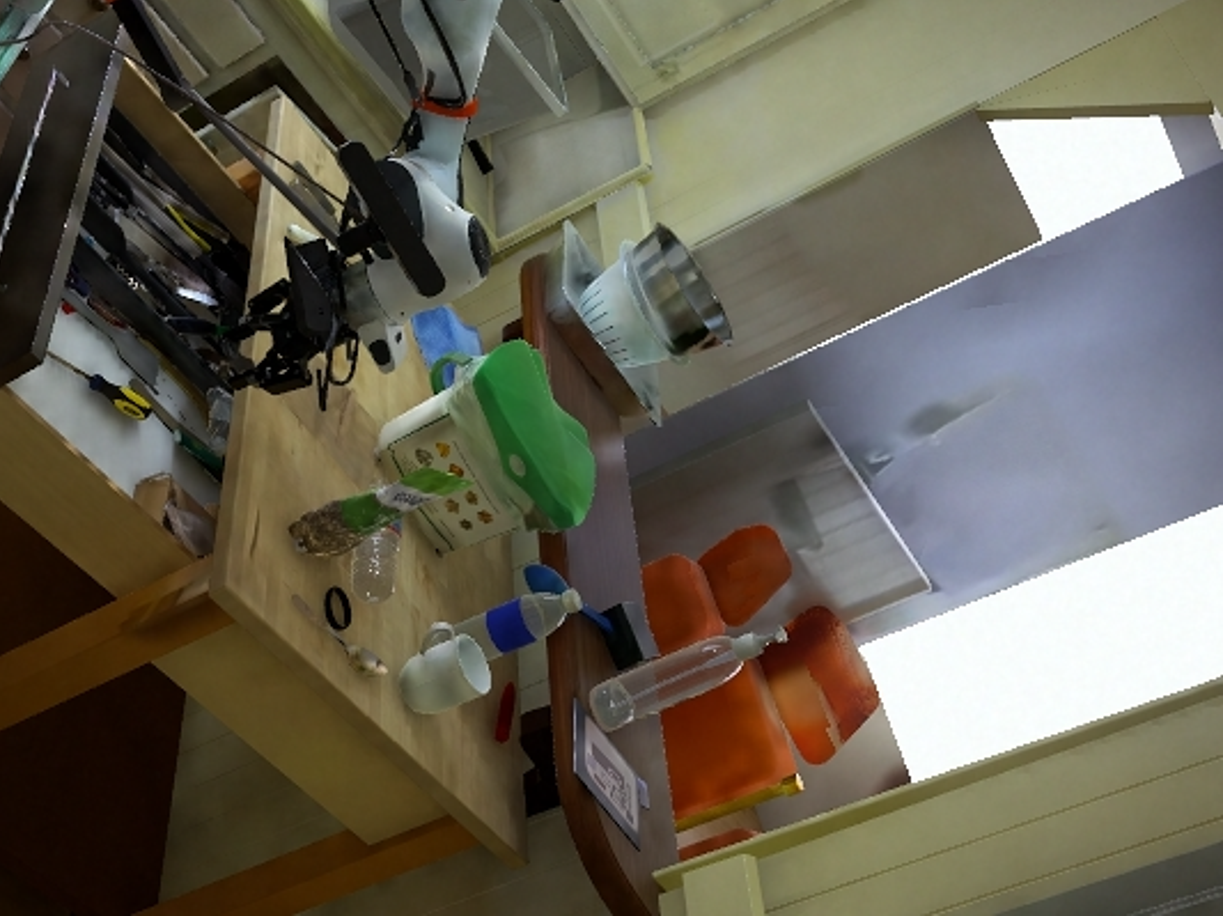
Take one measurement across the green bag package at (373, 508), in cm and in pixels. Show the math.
True span ≈ 21.0 cm
Edges: (296, 547), (446, 473)
Apparent span = √((446 - 296)² + (547 - 473)²) = 167 px
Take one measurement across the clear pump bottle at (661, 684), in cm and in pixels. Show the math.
True span ≈ 27.8 cm
Edges: (592, 713), (784, 633)
Apparent span = √((784 - 592)² + (713 - 633)²) = 208 px
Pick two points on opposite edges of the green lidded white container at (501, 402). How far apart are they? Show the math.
True span ≈ 28.5 cm
Edges: (434, 363), (531, 532)
Apparent span = √((531 - 434)² + (532 - 363)²) = 195 px
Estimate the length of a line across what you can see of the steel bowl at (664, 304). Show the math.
True span ≈ 21.6 cm
Edges: (645, 236), (703, 351)
Apparent span = √((703 - 645)² + (351 - 236)²) = 129 px
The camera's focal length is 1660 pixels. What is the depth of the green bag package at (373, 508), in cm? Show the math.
Distance = focal length · true span / apparent span = 1660 · 21.0 / 167 = 208.7 cm
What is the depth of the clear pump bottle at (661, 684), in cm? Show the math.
Distance = focal length · true span / apparent span = 1660 · 27.8 / 208 = 221.9 cm
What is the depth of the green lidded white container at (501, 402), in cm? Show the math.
Distance = focal length · true span / apparent span = 1660 · 28.5 / 195 = 242.6 cm
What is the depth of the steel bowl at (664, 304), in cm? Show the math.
Distance = focal length · true span / apparent span = 1660 · 21.6 / 129 = 278.0 cm
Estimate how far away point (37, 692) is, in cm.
201.5
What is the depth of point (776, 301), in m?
3.046
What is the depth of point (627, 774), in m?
2.223
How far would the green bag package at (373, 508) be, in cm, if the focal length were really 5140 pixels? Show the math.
Distance = focal length · true span / apparent span = 5140 · 21.0 / 167 = 646.3 cm
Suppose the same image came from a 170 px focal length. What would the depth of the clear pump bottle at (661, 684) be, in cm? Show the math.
Distance = focal length · true span / apparent span = 170 · 27.8 / 208 = 22.7 cm
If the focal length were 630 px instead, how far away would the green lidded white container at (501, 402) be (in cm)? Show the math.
Distance = focal length · true span / apparent span = 630 · 28.5 / 195 = 92.1 cm
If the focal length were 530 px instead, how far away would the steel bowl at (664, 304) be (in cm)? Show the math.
Distance = focal length · true span / apparent span = 530 · 21.6 / 129 = 88.7 cm
